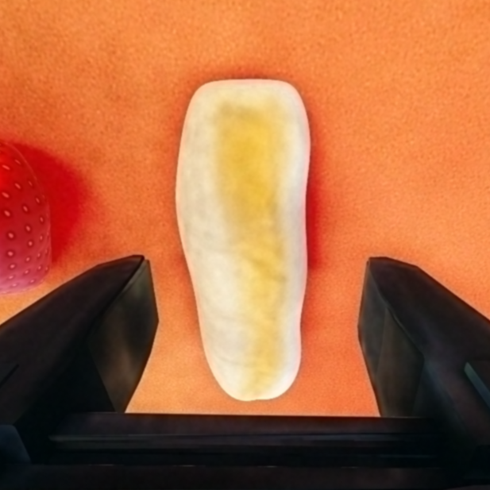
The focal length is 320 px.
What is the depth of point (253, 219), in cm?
7.4
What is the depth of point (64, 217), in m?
0.10
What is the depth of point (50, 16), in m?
0.08
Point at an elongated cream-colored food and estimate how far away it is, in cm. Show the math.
Position in the image: (237, 309)
Endpoints: (181, 238), (306, 241)
Span in pixels = sqrt((306 - 181)^2 + (241 - 238)^2) = 125 px
Actual span ≈ 3.2 cm
Depth = focal length * actual span / span in pixels = 320 * 3.2 / 125 = 8.2 cm
